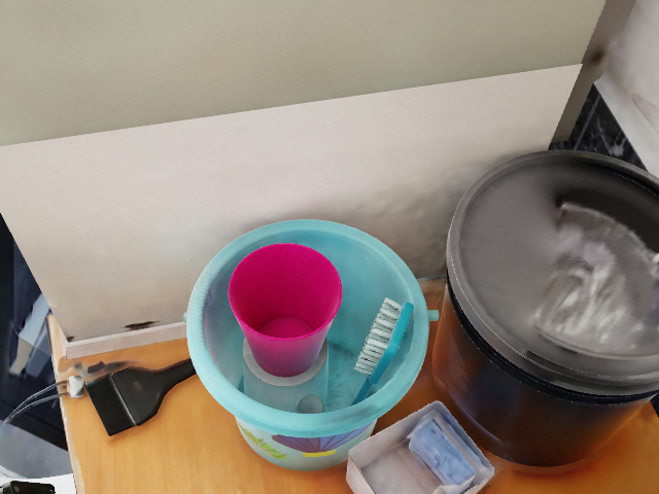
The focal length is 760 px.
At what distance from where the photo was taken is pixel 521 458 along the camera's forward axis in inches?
28.33

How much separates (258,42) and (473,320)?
26.2 centimetres

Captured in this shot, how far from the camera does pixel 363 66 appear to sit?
0.548m

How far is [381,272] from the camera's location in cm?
66.2

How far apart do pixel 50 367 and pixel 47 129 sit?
0.440m

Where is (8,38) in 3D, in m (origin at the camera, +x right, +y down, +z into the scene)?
(-0.193, -0.125, 0.460)

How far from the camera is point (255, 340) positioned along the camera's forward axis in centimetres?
59.6

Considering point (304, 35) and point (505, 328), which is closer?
point (304, 35)

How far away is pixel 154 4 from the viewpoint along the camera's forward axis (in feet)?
1.525

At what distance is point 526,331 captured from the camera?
0.584 m

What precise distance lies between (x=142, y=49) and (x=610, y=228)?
0.404m

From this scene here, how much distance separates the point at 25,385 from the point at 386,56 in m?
0.540

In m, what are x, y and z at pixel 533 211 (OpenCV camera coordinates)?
(0.174, -0.030, 0.651)

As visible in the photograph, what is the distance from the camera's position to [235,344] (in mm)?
718

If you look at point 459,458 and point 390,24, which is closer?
point 390,24

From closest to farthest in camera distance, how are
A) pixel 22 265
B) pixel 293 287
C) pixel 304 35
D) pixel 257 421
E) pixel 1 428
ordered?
pixel 304 35, pixel 257 421, pixel 293 287, pixel 22 265, pixel 1 428

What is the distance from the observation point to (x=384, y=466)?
72.3 cm

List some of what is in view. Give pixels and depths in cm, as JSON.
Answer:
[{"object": "black brush", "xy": [143, 399], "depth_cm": 74.7}, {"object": "blue soap bar", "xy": [451, 463], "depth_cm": 68.4}, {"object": "pink cup", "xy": [287, 327], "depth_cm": 69.0}, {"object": "teal brush", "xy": [390, 327], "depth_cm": 59.5}]
